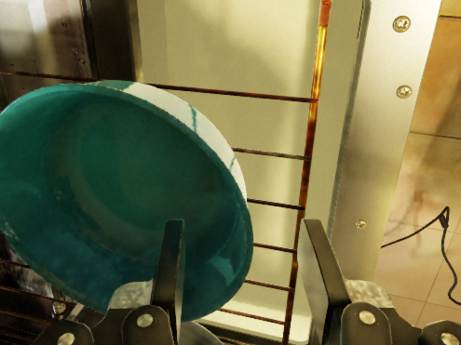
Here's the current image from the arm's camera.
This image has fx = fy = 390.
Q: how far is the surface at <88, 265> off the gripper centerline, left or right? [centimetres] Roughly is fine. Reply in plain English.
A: Around 7 cm to the left.
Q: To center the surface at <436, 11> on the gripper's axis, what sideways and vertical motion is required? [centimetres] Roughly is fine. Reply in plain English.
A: 10 cm to the right and 7 cm up should do it.
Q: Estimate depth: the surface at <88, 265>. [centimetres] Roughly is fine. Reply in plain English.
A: Roughly 20 cm from the viewpoint.
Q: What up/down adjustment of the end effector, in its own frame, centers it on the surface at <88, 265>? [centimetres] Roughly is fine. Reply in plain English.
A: That's 5 cm down, gripper frame.
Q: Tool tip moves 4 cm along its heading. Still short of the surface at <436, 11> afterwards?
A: Yes
